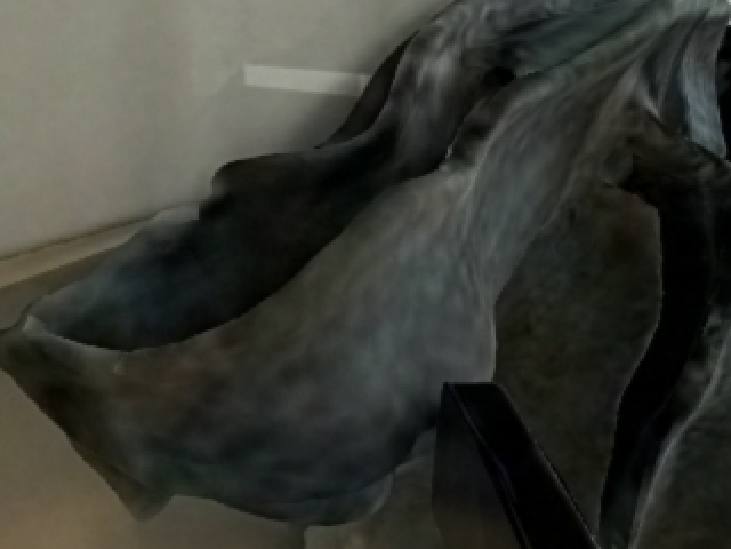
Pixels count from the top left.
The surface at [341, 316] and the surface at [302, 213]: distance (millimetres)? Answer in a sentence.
The segment joining the surface at [341, 316] and the surface at [302, 213] has a length of 27 mm.
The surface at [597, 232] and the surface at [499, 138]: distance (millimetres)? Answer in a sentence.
The segment joining the surface at [597, 232] and the surface at [499, 138] has a length of 43 mm.
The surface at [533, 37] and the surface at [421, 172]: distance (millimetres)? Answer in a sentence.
The segment joining the surface at [533, 37] and the surface at [421, 172] has a length of 28 mm.
